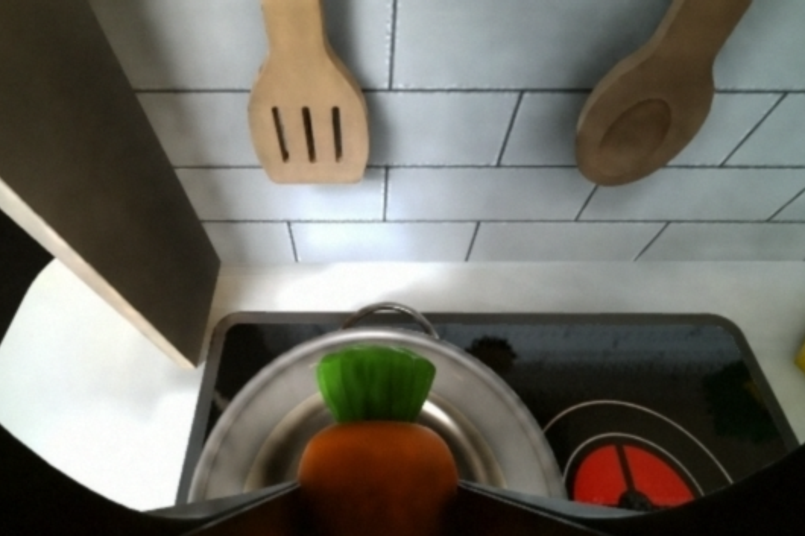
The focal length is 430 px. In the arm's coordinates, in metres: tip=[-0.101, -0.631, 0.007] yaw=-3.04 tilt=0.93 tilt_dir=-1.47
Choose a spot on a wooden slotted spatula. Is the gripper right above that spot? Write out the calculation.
Wooden slotted spatula: pixel (304, 58)
Where the gripper would land: (372, 501)
Error right in the image ≈ -0.019 m
Error up in the image ≈ 0.110 m
Image right, in the arm's axes = (cos(yaw), sin(yaw)) = (cos(-3.04), sin(-3.04)) = (-0.995, -0.101)
Image up, in the arm's axes = (-sin(yaw), cos(yaw)) = (0.101, -0.995)
Move = error right × image right + error up × image up = -0.019 × (-0.995, -0.101) + 0.110 × (0.101, -0.995) = (0.030, -0.108) m
Target = tip + move = (-0.101, -0.631) + (0.030, -0.108) = (-0.071, -0.739) m
Length of the move = √(0.030² + (-0.108)²) = 0.112 m
Lined up (within 0.02 m)? 0.112 ≥ 0.02, so no
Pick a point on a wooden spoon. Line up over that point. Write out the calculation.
Wooden spoon: pixel (690, 40)
Where the gripper would land: (372, 501)
Error right in the image ≈ 0.091 m
Error up in the image ≈ 0.109 m
Image right, in the arm's axes = (cos(yaw), sin(yaw)) = (cos(-3.04), sin(-3.04)) = (-0.995, -0.101)
Image up, in the arm's axes = (-sin(yaw), cos(yaw)) = (0.101, -0.995)
Move = error right × image right + error up × image up = 0.091 × (-0.995, -0.101) + 0.109 × (0.101, -0.995) = (-0.080, -0.118) m
Target = tip + move = (-0.101, -0.631) + (-0.080, -0.118) = (-0.181, -0.749) m
Length of the move = √((-0.080)² + (-0.118)²) = 0.143 m
Lined up before moving (within 0.02 m)? 0.143 ≥ 0.02, so no
